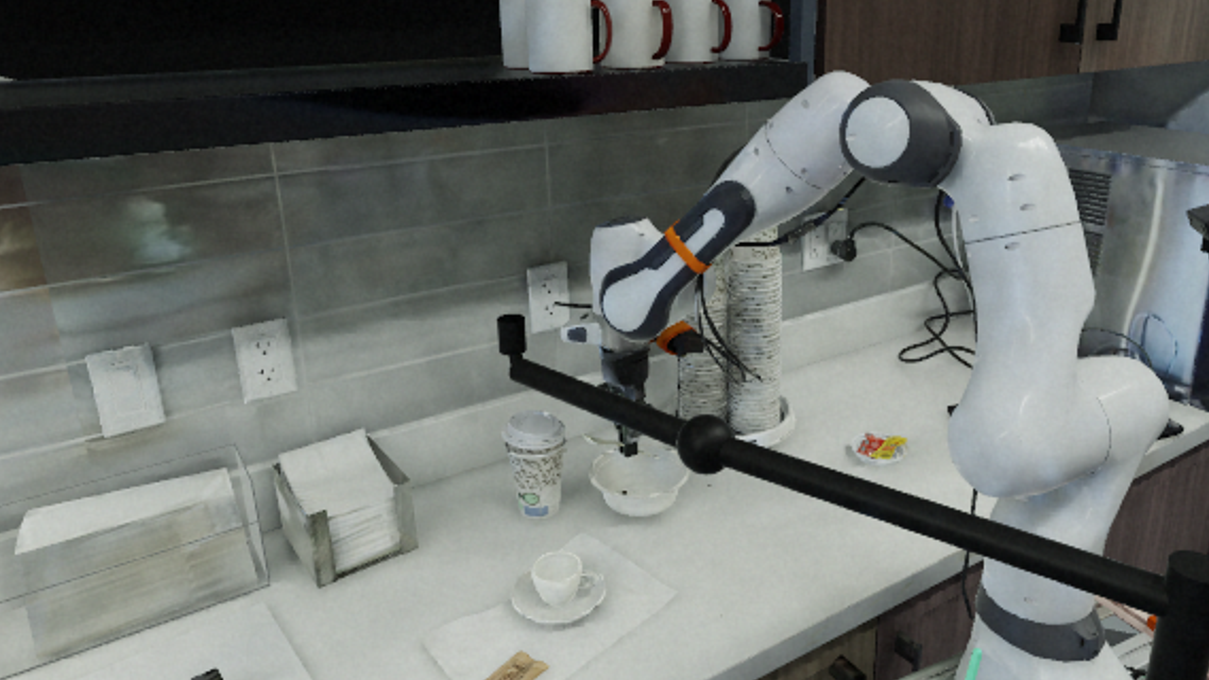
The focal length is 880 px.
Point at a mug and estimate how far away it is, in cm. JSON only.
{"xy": [553, 35], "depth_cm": 102.6}
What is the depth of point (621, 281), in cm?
107.9
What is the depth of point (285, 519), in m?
1.246
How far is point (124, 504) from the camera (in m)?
1.075
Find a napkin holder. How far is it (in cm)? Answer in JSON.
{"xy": [321, 570], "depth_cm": 115.5}
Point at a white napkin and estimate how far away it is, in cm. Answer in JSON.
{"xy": [466, 649], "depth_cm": 104.6}
